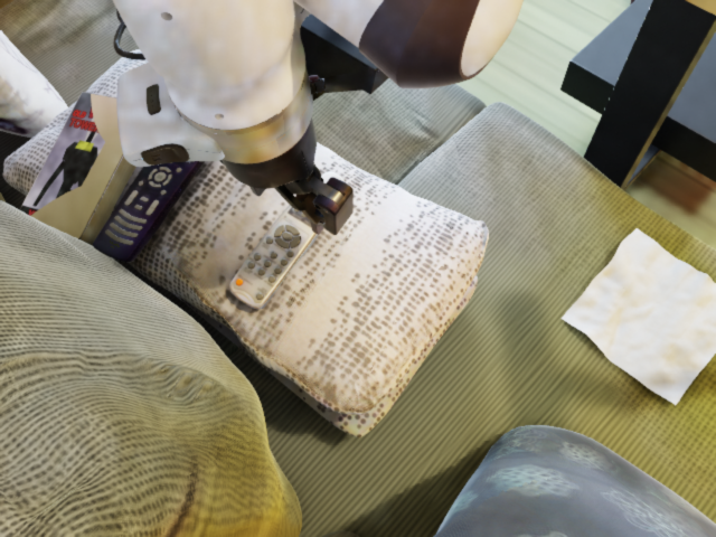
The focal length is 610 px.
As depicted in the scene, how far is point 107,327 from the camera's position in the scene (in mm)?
487

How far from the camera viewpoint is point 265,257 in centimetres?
63.1

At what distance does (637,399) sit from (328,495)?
0.376m

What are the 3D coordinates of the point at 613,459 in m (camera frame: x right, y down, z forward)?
(0.262, 0.195, 0.625)

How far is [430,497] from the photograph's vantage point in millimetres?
682

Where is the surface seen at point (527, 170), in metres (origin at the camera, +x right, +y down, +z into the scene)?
(0.236, -0.136, 0.850)

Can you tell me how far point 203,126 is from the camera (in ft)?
1.216

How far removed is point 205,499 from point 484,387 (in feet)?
1.367

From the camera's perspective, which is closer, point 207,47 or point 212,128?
point 207,47

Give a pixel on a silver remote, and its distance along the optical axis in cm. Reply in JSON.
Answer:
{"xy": [258, 272], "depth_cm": 62.5}

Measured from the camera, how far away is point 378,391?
60.1 cm

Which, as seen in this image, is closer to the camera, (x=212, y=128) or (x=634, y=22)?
(x=212, y=128)

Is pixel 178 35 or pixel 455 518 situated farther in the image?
pixel 455 518

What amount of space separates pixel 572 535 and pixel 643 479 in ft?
0.642

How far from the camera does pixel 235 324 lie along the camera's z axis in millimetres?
636

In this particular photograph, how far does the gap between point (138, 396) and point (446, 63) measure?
12.25 inches

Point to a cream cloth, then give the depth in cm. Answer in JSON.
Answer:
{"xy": [676, 310], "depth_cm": 74.3}

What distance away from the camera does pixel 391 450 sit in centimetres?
70.6

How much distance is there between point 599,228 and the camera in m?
0.804
